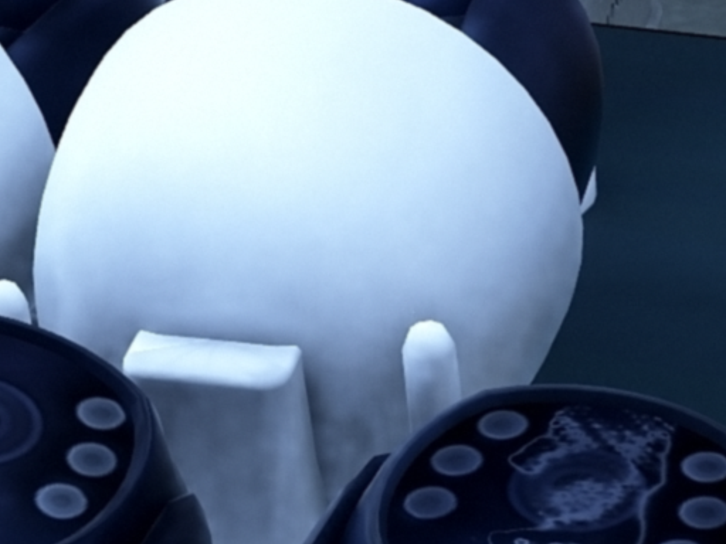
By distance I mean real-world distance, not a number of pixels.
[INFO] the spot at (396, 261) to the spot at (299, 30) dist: 56 millimetres
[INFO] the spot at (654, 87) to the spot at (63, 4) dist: 298 millimetres
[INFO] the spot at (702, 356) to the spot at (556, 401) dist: 315 millimetres
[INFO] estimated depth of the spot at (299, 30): 715 millimetres
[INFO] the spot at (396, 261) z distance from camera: 694 millimetres
